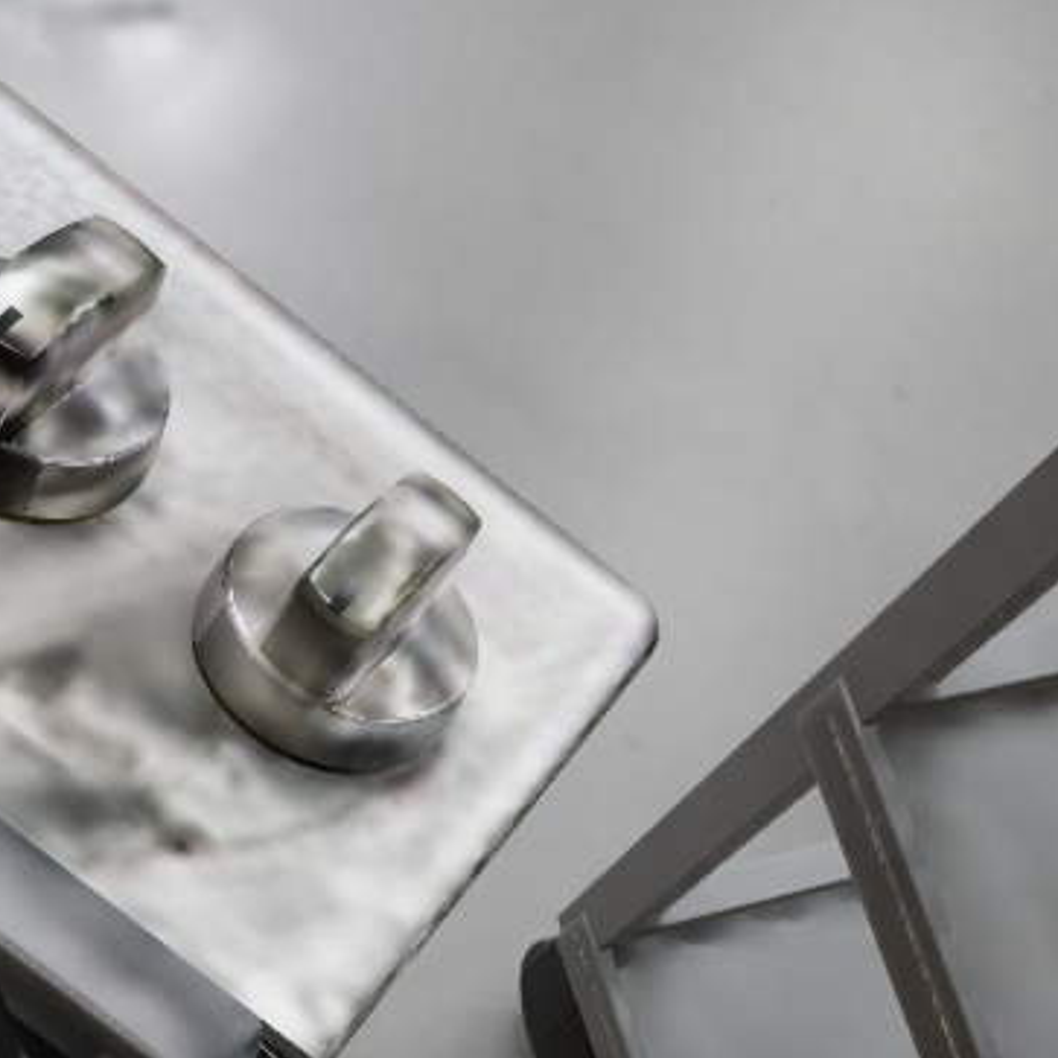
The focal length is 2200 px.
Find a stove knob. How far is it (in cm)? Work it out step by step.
Pixel: (1, 359)
Edges: (13, 256), (26, 524)
Span in pixels = √((26 - 13)² + (524 - 256)²) = 268 px
Physical span ≈ 4.5 cm
Depth = focal length · physical span / span in pixels = 2200 · 4.5 / 268 = 36.9 cm
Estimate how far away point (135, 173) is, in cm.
148.7
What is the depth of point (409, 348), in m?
1.520
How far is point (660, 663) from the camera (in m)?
1.507
